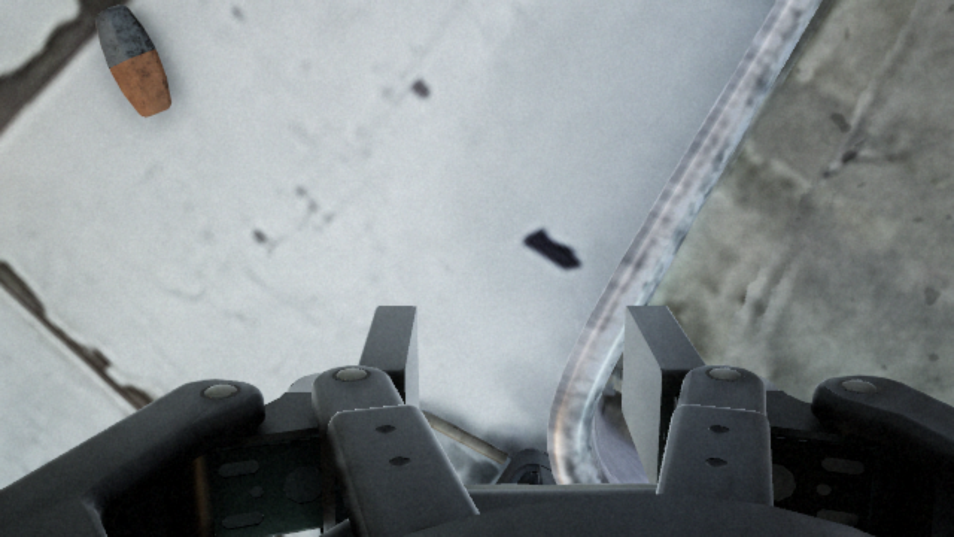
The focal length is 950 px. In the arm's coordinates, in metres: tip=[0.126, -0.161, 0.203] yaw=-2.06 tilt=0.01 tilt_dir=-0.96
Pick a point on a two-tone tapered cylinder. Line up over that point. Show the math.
Two-tone tapered cylinder: pixel (131, 70)
Spot straight below the gripper: (502, 234)
Error right in the picture ≈ -0.113 m
Error up in the picture ≈ 0.053 m
Picture right, in the arm's axes = (cos(yaw), sin(yaw)) = (cos(-2.06), sin(-2.06)) = (-0.470, -0.883)
Picture up, in the arm's axes = (-sin(yaw), cos(yaw)) = (0.883, -0.470)
Move = error right × picture right + error up × picture up = -0.113 × (-0.470, -0.883) + 0.053 × (0.883, -0.470) = (0.100, 0.075) m
Target = tip + move = (0.126, -0.161) + (0.100, 0.075) = (0.226, -0.086) m
Length of the move = √(0.100² + 0.075²) = 0.125 m
Already lined up (within 0.02 m)? 0.125 ≥ 0.02, so no
